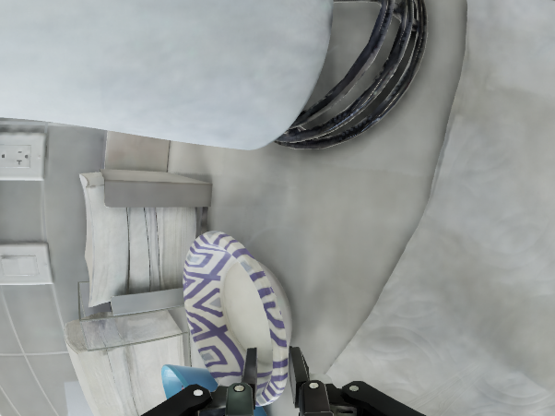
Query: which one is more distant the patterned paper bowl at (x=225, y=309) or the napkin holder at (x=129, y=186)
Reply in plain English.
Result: When the patterned paper bowl at (x=225, y=309) and the napkin holder at (x=129, y=186) are compared by camera distance, the farther is the patterned paper bowl.
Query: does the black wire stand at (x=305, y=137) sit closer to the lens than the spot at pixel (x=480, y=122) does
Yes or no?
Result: No
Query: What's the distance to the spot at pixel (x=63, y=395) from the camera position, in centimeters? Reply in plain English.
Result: Relative to the camera, the spot at pixel (x=63, y=395) sits at a depth of 28 centimeters.
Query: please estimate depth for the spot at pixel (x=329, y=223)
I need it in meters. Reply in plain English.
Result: The spot at pixel (x=329, y=223) is at a depth of 0.15 meters.
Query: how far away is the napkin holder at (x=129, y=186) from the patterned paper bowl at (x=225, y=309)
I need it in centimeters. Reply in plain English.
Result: Taking depth into account, the patterned paper bowl at (x=225, y=309) and the napkin holder at (x=129, y=186) are 15 centimeters apart.
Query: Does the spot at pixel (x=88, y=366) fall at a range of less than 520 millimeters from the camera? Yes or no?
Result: Yes
